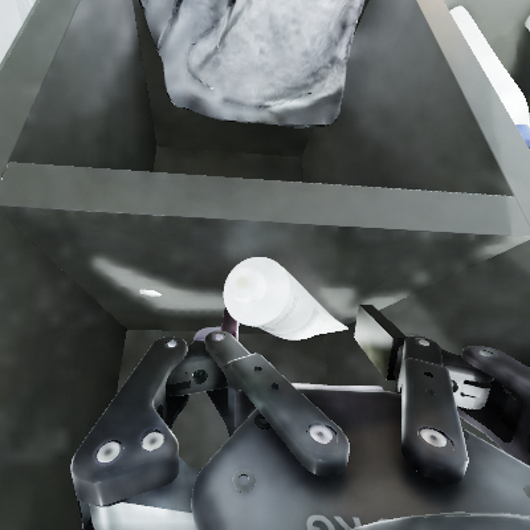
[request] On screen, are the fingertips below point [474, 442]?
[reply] No.
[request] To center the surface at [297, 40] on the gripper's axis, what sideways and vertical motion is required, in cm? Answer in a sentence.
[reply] Move the gripper 0.4cm right and 16.6cm up.
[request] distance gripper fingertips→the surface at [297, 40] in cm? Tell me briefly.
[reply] Approximately 18.0cm.
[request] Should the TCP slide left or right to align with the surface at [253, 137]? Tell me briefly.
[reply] left
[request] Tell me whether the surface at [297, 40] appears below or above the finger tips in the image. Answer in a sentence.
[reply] In the image, the surface at [297, 40] is above the finger tips.
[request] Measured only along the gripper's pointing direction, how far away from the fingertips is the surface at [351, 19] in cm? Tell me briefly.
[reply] 11.1cm forward.
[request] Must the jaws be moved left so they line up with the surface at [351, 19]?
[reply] no
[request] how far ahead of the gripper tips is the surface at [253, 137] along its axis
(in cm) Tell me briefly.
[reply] About 23.2cm, forward only.
